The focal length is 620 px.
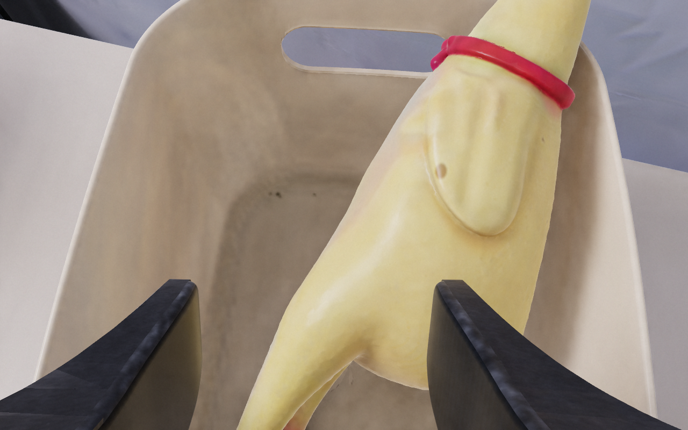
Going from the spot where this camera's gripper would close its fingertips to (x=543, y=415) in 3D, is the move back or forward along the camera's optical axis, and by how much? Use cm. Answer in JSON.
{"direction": "back", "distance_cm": 5.1}

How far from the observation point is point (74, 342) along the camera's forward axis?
0.650 ft

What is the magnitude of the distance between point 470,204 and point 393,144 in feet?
0.121

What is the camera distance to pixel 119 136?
223 mm

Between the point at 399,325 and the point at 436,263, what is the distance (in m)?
0.024

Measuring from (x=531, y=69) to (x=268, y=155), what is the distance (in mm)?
179

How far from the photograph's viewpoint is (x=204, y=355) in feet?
1.050

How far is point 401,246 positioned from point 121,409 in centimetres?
12.8

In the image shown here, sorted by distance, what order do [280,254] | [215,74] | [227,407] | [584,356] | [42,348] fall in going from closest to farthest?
[42,348]
[584,356]
[215,74]
[227,407]
[280,254]

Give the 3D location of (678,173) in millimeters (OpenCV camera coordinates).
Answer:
(203, -25, 377)

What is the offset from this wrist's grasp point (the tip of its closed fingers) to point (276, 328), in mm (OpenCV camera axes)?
(-31, 39, 206)

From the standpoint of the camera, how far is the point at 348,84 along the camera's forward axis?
0.300 metres

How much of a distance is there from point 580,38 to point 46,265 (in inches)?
11.87

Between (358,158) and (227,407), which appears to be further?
(358,158)

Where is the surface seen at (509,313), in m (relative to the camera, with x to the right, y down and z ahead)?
(0.055, 0.033, 0.207)

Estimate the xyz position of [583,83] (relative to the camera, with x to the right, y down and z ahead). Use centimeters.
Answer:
(9.1, -5.0, 23.5)

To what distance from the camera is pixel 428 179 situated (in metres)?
0.200

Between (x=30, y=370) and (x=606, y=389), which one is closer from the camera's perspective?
(x=606, y=389)

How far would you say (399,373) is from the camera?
0.700 feet

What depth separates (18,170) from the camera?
38.2 cm

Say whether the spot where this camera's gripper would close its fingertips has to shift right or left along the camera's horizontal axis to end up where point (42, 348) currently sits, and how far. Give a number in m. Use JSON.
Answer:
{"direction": "left", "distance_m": 0.084}

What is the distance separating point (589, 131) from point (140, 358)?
192mm

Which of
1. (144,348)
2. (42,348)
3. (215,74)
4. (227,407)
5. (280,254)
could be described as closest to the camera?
(144,348)

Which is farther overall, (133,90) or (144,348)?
(133,90)

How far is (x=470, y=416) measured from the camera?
9.7 cm

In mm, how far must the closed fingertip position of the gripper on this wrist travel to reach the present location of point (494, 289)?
93

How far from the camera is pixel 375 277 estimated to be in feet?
0.651
